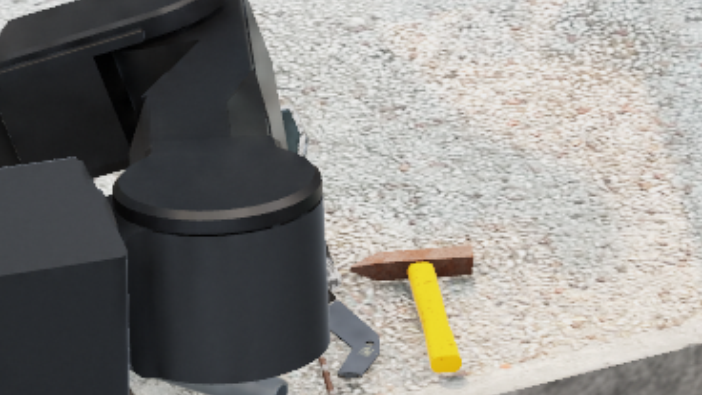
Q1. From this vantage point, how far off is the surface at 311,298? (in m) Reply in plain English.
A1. Roughly 2.06 metres from the viewpoint.

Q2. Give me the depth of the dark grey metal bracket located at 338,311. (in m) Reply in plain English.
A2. Around 2.68 metres.

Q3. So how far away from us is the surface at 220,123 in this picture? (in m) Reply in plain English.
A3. Approximately 2.19 metres.

